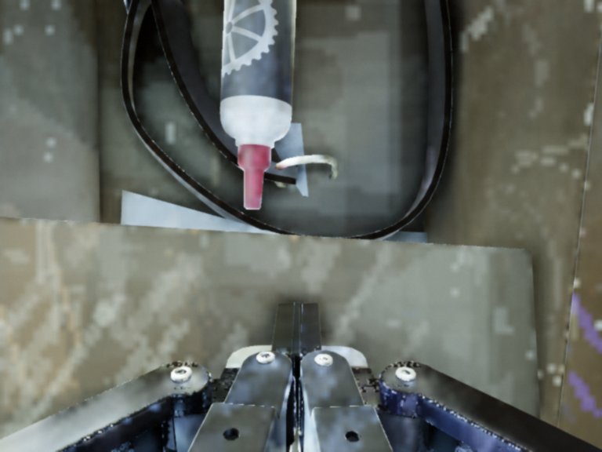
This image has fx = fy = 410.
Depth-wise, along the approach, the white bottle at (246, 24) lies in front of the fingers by 8.8 cm.
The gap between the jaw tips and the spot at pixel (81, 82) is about 18.9 cm.
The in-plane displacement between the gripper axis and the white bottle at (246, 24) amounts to 2.6 cm left and 12.2 cm up.
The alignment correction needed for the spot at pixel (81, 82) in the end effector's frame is 12.2 cm left and 9.7 cm up.
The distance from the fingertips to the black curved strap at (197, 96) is 15.1 cm.
